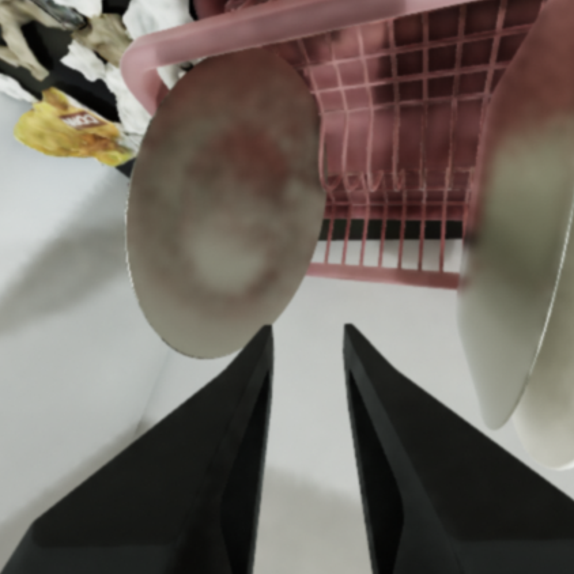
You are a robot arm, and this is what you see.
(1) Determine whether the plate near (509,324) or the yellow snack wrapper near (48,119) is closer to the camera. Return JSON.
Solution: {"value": "plate"}
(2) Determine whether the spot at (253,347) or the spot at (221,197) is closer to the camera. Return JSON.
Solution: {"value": "spot at (253,347)"}
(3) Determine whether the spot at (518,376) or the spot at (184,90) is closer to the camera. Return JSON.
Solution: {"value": "spot at (518,376)"}
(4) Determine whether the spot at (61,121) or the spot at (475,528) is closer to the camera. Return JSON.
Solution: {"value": "spot at (475,528)"}
